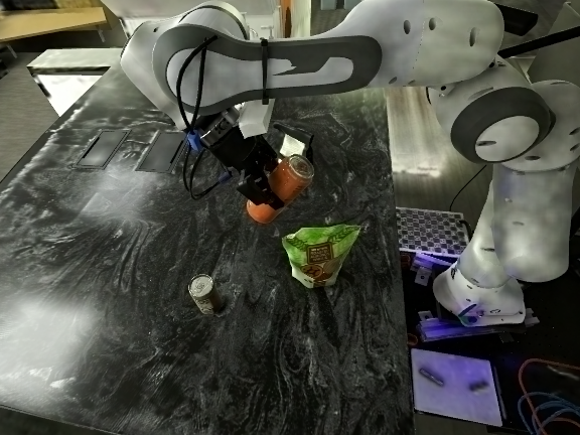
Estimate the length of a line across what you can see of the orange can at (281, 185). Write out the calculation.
True size ≈ 15.8 cm
Opposite edges: (251, 216), (307, 160)
Size in the image = √((307 − 251)² + (216 − 160)²) = 79 px
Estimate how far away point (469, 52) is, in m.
0.384
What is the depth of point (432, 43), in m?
0.378
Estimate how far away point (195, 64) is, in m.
0.348
